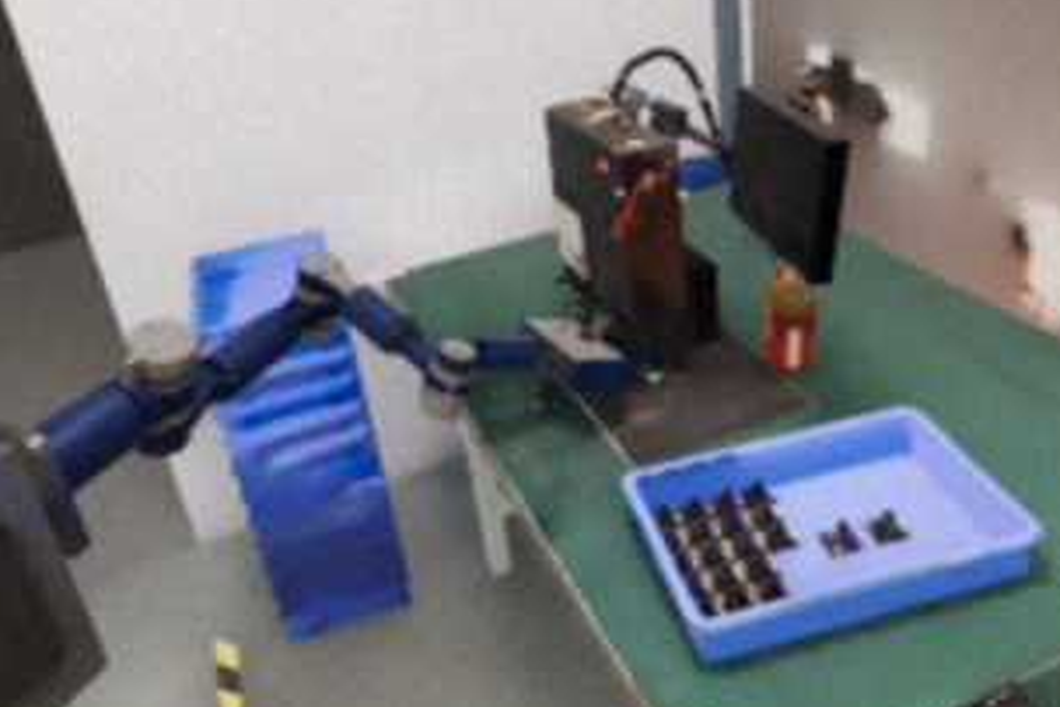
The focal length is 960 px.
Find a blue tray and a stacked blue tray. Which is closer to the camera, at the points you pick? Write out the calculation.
Blue tray: at (935, 488), depth ≈ 111.8 cm
Stacked blue tray: at (285, 393), depth ≈ 181.5 cm
Compare the depths: 111.8 < 181.5
Closer to the camera: blue tray
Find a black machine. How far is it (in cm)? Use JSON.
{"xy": [662, 278], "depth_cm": 129.3}
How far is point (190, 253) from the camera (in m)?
2.103
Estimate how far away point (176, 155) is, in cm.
201.9
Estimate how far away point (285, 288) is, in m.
1.995
